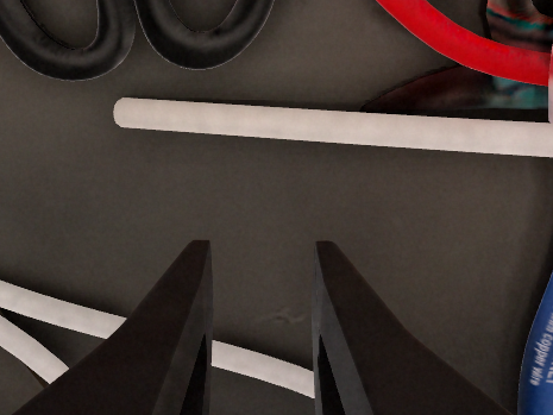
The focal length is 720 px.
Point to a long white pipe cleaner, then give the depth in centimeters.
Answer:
[307,123], 15.1 centimeters

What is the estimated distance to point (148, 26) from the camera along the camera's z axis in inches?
5.79

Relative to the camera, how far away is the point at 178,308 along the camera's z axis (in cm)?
8.5

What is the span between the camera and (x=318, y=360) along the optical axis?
0.105 m

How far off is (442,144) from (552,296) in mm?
55

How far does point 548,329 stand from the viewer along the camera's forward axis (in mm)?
178

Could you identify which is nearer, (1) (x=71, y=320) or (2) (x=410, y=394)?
(2) (x=410, y=394)

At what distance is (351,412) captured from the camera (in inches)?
3.02

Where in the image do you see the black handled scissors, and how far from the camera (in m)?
(189,49), 0.149 m

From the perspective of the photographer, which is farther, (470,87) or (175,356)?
(470,87)

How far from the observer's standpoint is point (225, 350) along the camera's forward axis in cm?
20.0

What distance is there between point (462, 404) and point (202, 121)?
103 mm

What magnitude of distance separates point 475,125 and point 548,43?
0.021 m

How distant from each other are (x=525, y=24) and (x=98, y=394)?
111 mm

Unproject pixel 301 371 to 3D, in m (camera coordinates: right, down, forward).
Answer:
(0.007, 0.046, 0.202)

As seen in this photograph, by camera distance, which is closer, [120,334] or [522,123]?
[120,334]

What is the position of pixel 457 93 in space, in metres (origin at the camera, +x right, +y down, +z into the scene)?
(0.038, -0.024, 0.151)

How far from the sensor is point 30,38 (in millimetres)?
151

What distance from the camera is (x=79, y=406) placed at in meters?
0.064
